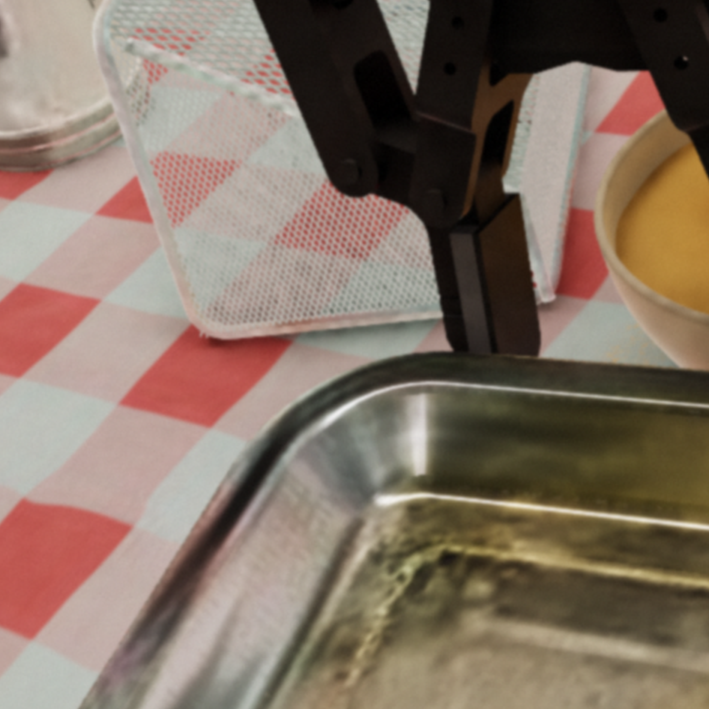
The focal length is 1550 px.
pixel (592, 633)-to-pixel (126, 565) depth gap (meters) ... 0.144
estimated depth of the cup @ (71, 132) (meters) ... 0.596
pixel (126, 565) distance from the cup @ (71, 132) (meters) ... 0.232
